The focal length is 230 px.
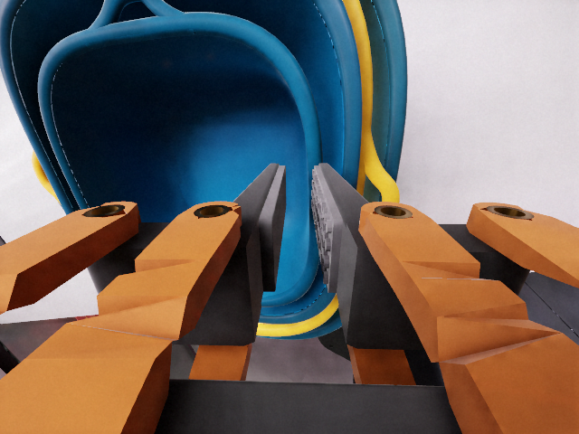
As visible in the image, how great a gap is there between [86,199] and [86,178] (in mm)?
15

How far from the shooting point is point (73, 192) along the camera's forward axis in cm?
16.6

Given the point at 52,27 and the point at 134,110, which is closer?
the point at 52,27

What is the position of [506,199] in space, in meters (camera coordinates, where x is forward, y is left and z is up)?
(0.193, -0.180, 0.015)

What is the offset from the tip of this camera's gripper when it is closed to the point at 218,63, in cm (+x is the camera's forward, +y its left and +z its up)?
(3.3, 4.8, 8.0)

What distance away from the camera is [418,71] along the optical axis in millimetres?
176

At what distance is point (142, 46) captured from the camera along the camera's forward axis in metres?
0.121

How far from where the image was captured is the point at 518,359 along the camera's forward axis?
0.015 meters

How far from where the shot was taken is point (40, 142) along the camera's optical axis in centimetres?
15.7

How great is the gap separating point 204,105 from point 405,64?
15.5 centimetres

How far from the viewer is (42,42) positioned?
135 millimetres

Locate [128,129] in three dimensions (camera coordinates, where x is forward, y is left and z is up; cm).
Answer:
(18.5, 12.8, 6.9)

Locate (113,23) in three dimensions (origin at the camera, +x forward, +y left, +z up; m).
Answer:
(0.112, 0.084, 0.092)

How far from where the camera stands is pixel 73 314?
47.1cm

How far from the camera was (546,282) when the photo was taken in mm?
554

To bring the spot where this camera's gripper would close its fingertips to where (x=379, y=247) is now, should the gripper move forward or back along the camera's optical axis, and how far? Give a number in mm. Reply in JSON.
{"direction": "back", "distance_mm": 78}

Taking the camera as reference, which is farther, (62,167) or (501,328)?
(62,167)

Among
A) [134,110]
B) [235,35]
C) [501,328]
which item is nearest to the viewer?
[501,328]

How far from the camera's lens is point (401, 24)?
0.094 m

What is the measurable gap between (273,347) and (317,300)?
58.64 inches

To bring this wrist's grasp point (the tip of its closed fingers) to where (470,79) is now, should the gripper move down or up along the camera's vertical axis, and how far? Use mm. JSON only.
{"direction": "up", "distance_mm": 87}

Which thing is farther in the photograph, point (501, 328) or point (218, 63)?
point (218, 63)

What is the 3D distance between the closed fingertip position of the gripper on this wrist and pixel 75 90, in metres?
0.156

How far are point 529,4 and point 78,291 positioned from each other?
672 millimetres

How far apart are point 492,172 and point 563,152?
0.043m

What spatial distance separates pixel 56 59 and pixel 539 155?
1.055ft

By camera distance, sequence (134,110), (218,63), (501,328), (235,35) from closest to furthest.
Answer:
(501,328), (235,35), (218,63), (134,110)
